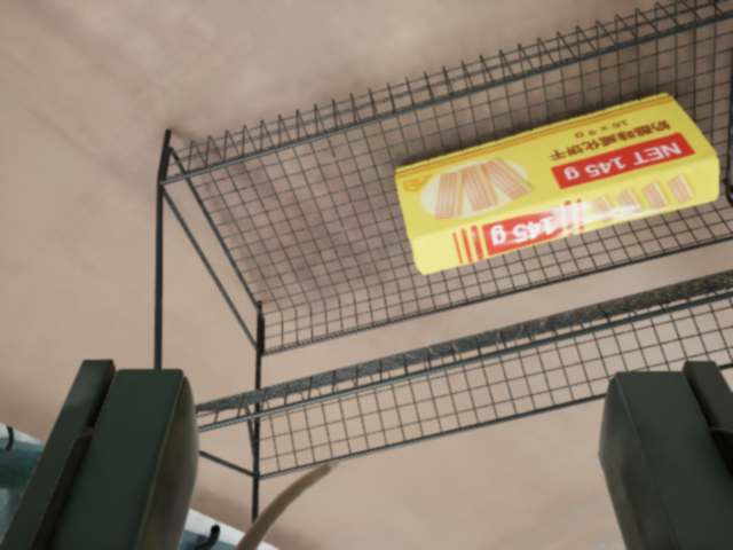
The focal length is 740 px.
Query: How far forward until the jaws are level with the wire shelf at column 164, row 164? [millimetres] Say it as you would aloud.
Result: Three hundred thirty-six millimetres
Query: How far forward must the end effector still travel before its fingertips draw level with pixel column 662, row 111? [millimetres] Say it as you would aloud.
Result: Three hundred sixty-five millimetres
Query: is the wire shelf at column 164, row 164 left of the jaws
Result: Yes
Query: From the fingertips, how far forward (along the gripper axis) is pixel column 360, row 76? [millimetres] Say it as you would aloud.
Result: Three hundred eighty-seven millimetres
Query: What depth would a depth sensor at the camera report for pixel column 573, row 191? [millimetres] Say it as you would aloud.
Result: Four hundred fifty-seven millimetres
